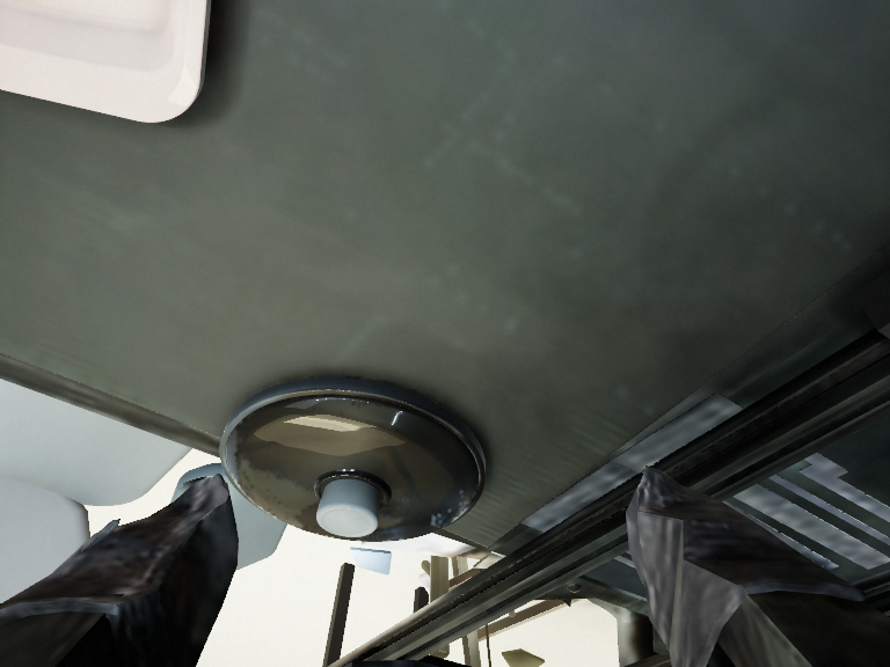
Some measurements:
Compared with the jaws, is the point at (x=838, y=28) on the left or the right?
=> right
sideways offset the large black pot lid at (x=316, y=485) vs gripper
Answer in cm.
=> 5 cm to the left
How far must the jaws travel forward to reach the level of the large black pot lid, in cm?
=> about 12 cm
